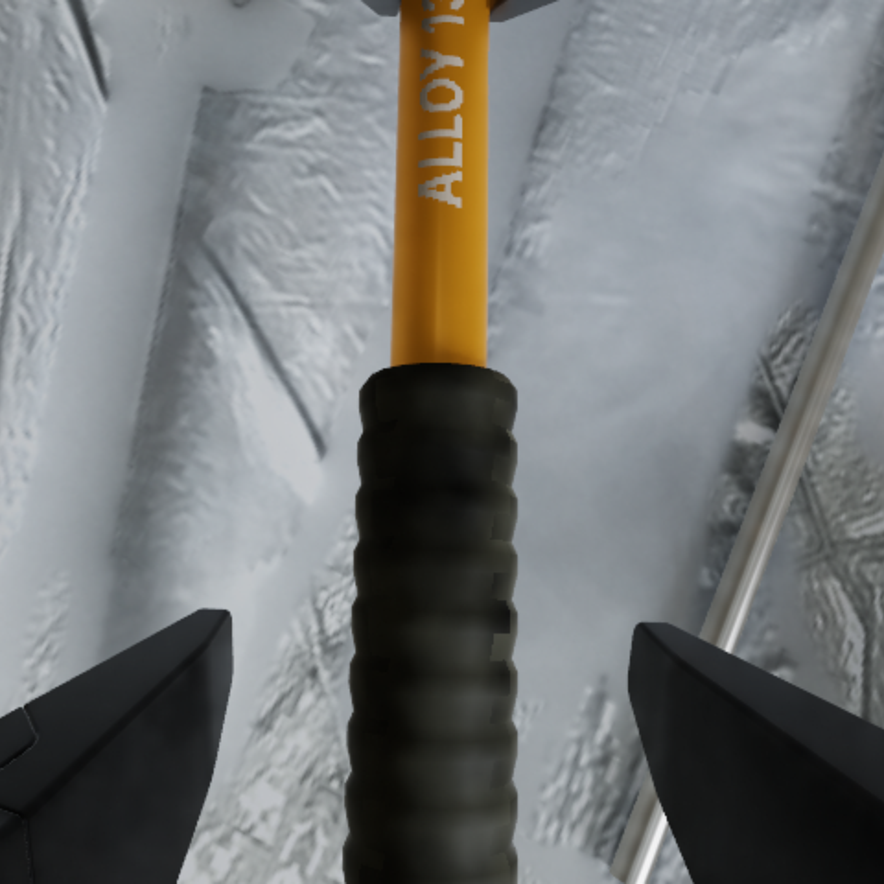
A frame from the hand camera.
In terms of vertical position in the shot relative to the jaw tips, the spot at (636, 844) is further down.
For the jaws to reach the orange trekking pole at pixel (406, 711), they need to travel 0.1 inches left, 0.5 inches down and 0.2 inches forward.
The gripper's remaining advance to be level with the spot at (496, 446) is 1.0 inches.
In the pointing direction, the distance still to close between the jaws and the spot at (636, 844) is 4.4 inches.
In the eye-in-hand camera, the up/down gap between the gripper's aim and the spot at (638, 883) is 5.4 inches down.
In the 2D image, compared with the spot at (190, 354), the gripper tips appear lower.
